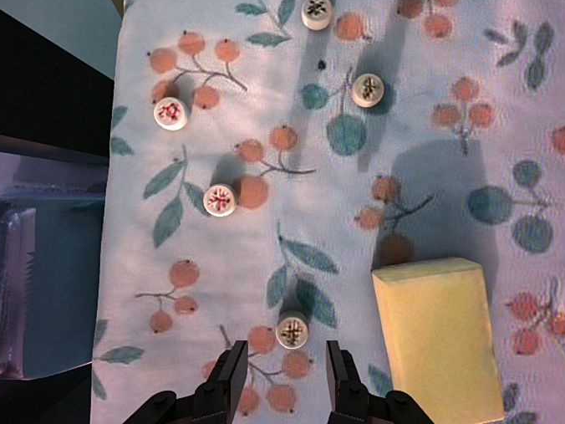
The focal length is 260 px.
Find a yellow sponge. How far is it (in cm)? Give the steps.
Location: (419, 314)
Edge pixels: (386, 351), (492, 336)
Apparent size = √((492 - 386)² + (351 - 336)²) = 107 px
Real size ≈ 6.9 cm
Distance from the camera = focal length · real size / apparent size = 260 · 6.9 / 107 = 16.8 cm
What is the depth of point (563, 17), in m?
0.210
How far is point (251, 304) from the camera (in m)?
0.195
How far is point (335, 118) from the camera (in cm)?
20.5
